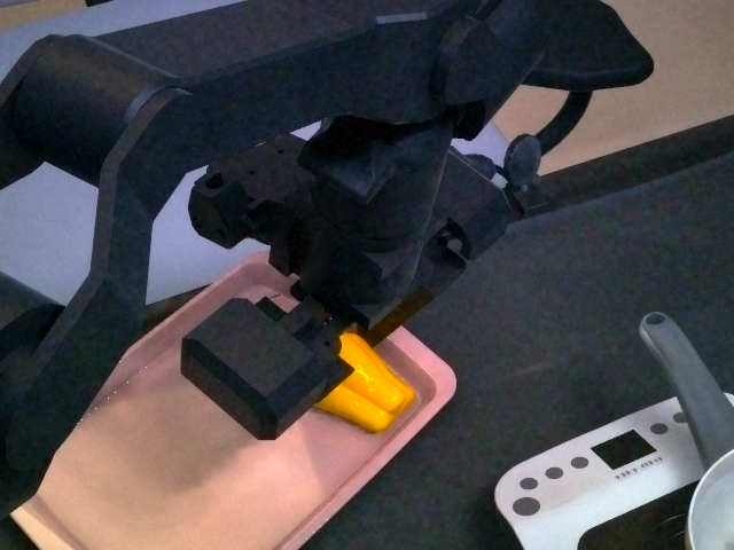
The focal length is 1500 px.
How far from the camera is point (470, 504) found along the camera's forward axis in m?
0.764

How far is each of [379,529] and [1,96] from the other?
380 millimetres

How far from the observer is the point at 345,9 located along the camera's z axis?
54.8cm

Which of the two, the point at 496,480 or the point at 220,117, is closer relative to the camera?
the point at 220,117

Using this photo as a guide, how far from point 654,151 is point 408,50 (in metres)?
0.415

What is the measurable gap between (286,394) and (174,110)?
266mm

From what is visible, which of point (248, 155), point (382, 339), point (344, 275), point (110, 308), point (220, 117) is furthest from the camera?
point (382, 339)

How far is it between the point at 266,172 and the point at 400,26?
0.605 feet

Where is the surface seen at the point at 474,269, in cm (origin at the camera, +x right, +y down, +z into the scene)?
(6.2, -0.3, 87.0)

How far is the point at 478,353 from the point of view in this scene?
0.829 m

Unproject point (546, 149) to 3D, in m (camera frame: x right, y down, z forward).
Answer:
(0.159, -0.112, 1.330)

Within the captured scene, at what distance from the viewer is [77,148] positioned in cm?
43.3

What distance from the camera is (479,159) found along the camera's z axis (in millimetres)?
882

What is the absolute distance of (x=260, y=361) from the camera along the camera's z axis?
26.92 inches

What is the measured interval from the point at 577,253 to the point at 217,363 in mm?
281

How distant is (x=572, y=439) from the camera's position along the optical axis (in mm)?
767

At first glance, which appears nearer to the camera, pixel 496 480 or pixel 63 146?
pixel 63 146

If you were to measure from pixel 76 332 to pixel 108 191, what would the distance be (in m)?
0.041

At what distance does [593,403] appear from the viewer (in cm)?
80.9

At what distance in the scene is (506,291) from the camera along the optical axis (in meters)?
0.860

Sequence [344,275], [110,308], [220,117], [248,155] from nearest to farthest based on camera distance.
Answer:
[110,308] < [220,117] < [344,275] < [248,155]

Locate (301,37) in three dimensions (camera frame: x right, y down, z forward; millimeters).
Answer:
(-22, -81, 511)

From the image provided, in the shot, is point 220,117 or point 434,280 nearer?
point 220,117
